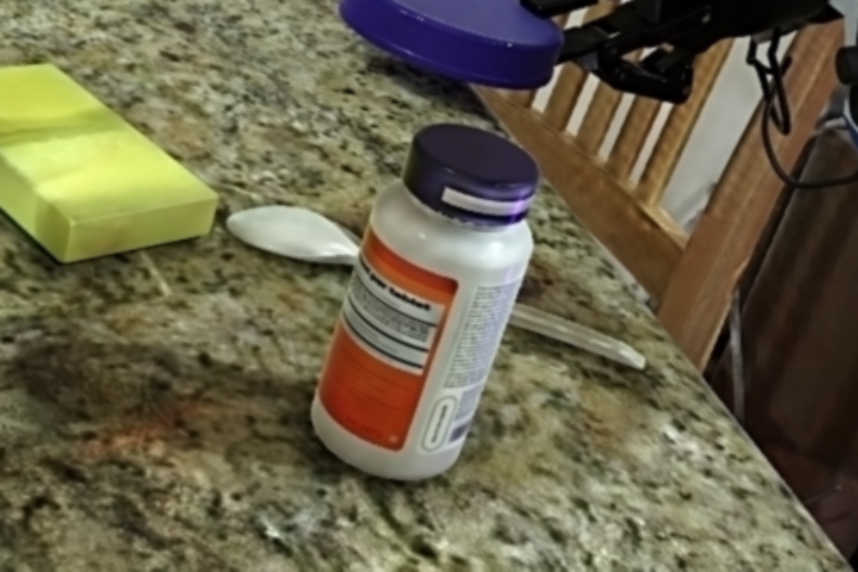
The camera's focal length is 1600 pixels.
Calculate the distance from the yellow green sponge seen at <131, 185> to the pill bottle seen at <429, 302>.
=> approx. 15.6 cm
the pill bottle seen at <429, 302>, width
=> approx. 4.9 cm
At what distance from the camera does the white spoon seen at <276, 224> appear?
=> approx. 60.6 cm
Say which is more distant from the camera: the pill bottle seen at <429, 302> or the yellow green sponge seen at <131, 185>.
=> the yellow green sponge
